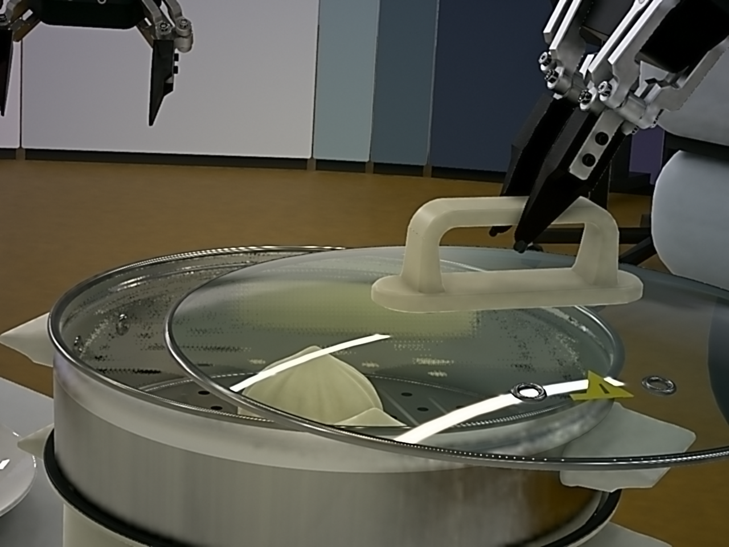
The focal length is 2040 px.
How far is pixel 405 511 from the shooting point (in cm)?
92.9

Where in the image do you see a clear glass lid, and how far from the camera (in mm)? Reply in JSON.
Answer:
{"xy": [443, 376], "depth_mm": 773}

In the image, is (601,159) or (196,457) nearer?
(601,159)

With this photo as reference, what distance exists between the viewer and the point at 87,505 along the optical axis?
987 millimetres

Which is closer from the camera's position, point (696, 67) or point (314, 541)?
point (696, 67)

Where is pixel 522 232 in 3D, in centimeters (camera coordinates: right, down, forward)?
(6.4, -1.7, 83.3)

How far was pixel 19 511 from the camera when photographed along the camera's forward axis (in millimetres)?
1364

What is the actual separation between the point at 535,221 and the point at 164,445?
0.715ft

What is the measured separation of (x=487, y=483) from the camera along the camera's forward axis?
3.088ft

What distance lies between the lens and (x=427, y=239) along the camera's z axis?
0.825 meters

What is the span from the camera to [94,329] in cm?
111.1

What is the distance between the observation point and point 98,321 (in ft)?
3.655

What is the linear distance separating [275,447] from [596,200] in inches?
56.47

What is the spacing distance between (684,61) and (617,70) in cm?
3.0

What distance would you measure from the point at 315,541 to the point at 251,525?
30 millimetres

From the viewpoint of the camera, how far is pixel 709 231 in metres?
1.445

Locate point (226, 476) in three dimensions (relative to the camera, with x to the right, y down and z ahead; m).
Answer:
(-0.063, 0.092, 0.928)

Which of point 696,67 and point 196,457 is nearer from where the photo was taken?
point 696,67
